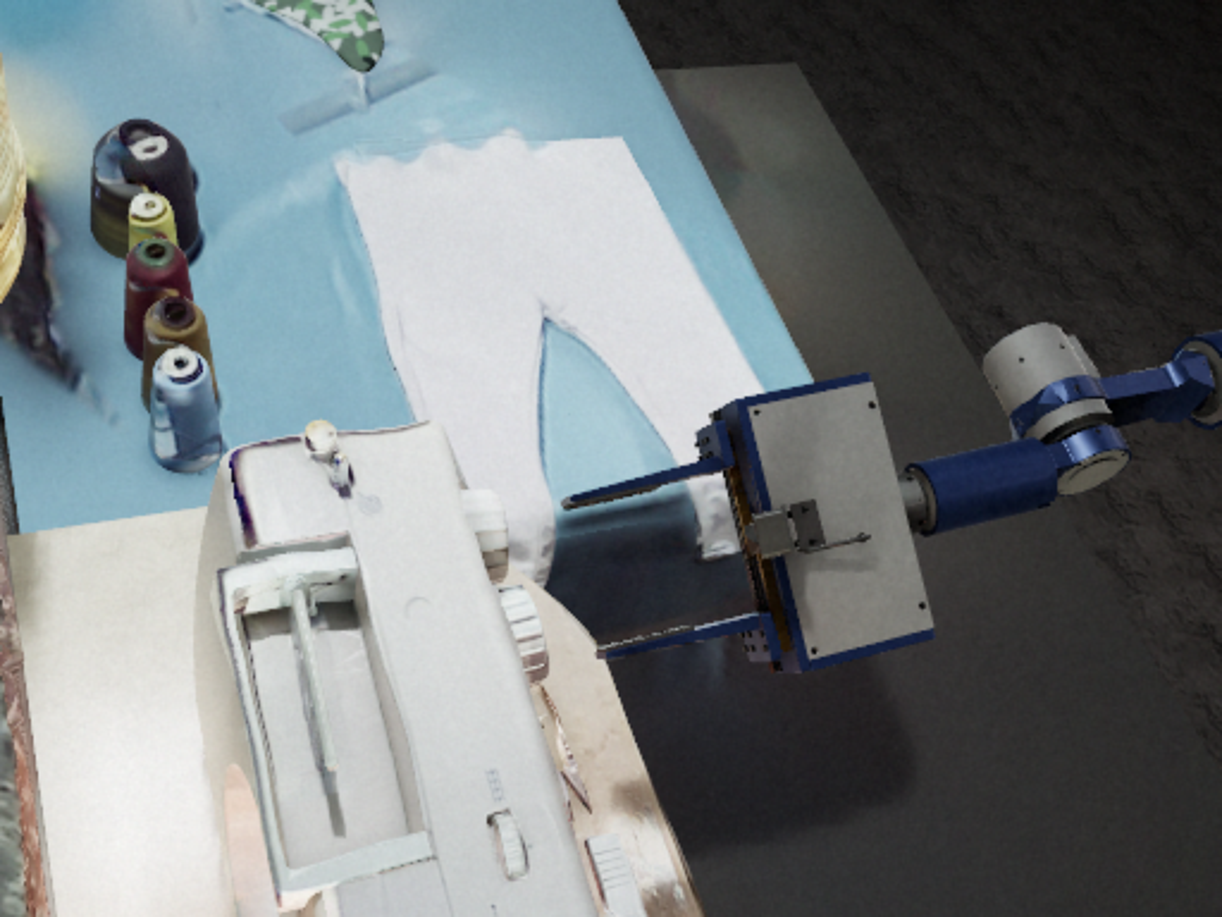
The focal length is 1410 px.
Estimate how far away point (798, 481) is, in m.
0.776
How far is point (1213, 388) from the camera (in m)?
0.860
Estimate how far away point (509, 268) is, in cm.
132.9
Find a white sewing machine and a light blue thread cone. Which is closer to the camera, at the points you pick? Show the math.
White sewing machine: at (428, 755), depth: about 58.8 cm
Light blue thread cone: at (170, 445), depth: about 109.7 cm
Compare the depths: 58.8 < 109.7
Closer: white sewing machine
